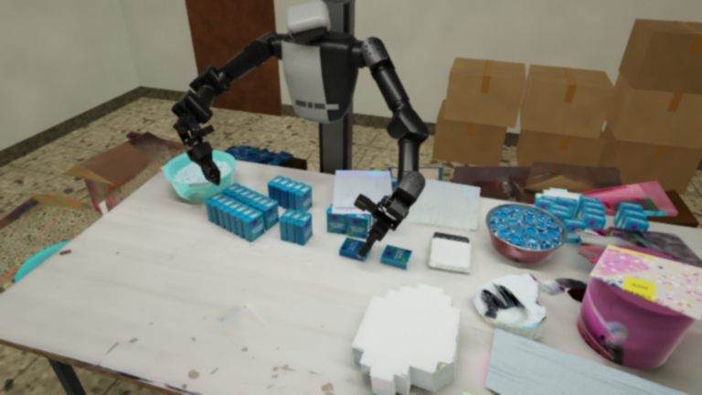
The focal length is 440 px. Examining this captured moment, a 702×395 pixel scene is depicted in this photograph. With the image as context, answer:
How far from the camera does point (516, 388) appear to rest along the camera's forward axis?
1200 millimetres

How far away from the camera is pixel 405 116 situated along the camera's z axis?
5.167ft

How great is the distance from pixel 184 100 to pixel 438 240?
1109 millimetres

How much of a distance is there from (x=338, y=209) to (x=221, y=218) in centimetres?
47.5

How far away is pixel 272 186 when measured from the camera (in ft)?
6.264

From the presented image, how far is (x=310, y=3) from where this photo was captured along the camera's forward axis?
5.189 ft

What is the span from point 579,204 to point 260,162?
1674 millimetres

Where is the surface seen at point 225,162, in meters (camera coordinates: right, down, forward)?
(-0.603, -0.169, 2.125)

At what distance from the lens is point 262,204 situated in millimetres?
1788

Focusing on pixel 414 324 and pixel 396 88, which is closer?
pixel 414 324

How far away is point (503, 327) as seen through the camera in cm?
138.1

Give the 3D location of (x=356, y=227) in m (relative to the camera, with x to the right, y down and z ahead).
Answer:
(0.020, 0.117, 1.742)

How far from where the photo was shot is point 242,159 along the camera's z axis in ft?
8.520

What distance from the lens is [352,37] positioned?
170.8 centimetres

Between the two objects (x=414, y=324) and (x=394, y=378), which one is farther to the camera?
(x=414, y=324)

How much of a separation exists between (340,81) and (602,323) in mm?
1206

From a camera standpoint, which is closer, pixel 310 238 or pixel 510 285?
pixel 510 285
